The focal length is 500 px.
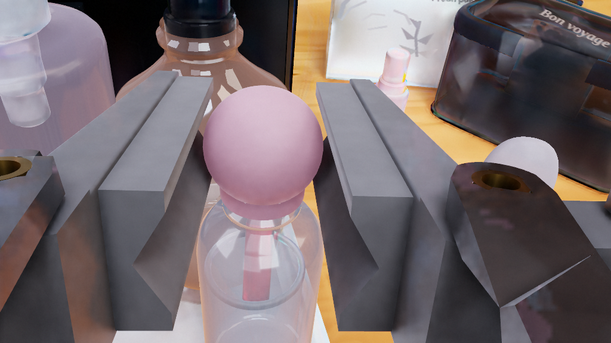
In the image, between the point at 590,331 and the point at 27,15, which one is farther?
the point at 27,15

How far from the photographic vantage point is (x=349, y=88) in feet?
0.353

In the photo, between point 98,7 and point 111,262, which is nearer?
point 111,262

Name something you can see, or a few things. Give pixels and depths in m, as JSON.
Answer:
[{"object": "round pink cap", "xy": [272, 158], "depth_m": 0.095}]

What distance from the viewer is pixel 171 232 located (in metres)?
0.078

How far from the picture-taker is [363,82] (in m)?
0.109

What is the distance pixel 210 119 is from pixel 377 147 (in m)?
0.040

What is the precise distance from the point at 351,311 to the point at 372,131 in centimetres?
3.0

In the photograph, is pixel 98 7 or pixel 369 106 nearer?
pixel 369 106

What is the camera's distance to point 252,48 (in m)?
0.329

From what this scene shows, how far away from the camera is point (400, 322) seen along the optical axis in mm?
66

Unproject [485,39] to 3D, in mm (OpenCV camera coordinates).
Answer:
(137, -101, 384)

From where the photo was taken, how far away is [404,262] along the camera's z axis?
0.065m

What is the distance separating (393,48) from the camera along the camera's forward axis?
29.6 cm

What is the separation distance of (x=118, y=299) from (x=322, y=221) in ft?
0.128

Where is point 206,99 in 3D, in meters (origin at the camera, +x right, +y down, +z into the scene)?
(-0.019, -0.014, 0.099)

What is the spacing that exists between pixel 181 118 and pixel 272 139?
19 mm

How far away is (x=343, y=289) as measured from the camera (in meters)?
0.071
